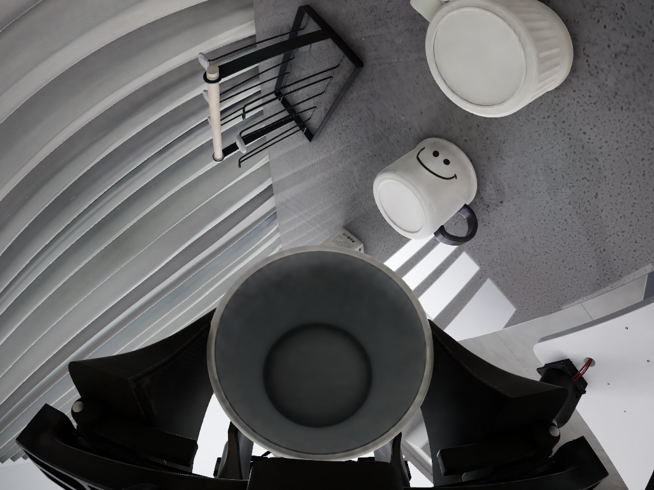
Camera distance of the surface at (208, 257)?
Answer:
It's about 958mm away.
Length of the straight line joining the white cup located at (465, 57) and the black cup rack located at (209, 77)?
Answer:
Just about 246mm.
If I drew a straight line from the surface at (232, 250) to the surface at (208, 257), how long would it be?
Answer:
About 134mm, straight-line.
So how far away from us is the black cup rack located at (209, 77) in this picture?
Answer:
256mm from the camera.
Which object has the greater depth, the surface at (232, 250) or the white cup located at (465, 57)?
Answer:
That would be the surface at (232, 250).
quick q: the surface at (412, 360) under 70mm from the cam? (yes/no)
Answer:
no
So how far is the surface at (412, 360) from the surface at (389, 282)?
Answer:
~33mm
